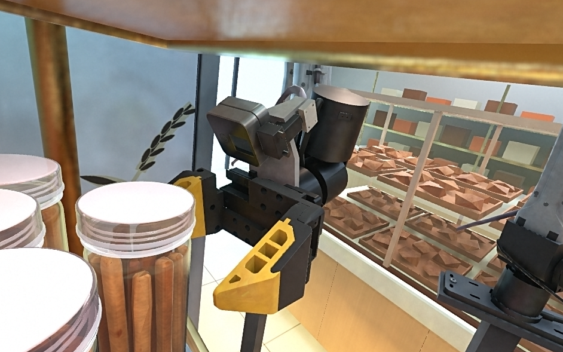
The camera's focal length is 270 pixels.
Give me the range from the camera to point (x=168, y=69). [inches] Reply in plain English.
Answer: 21.7 inches from the camera.
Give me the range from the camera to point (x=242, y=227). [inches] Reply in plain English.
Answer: 10.0 inches from the camera.
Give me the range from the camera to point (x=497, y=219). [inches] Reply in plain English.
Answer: 16.6 inches from the camera.
